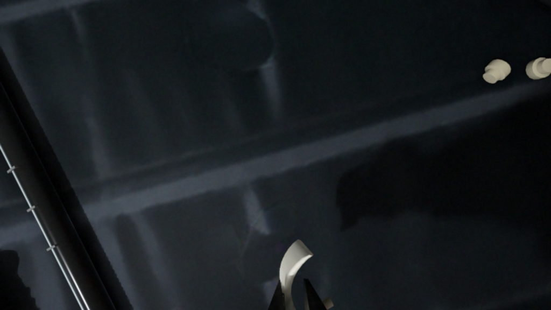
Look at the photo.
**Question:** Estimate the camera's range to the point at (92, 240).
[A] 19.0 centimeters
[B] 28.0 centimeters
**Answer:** [A] 19.0 centimeters

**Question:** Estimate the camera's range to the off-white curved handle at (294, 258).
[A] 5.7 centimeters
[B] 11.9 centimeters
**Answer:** [B] 11.9 centimeters

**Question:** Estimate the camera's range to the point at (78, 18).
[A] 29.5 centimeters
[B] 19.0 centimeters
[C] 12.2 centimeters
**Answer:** [B] 19.0 centimeters

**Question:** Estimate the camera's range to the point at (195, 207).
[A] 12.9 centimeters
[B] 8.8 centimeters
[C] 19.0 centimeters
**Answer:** [C] 19.0 centimeters

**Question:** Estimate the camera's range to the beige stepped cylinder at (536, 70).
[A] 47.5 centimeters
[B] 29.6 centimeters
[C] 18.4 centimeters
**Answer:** [C] 18.4 centimeters

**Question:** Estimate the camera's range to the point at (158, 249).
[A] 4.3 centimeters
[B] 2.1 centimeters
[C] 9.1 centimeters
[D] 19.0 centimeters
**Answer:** [D] 19.0 centimeters

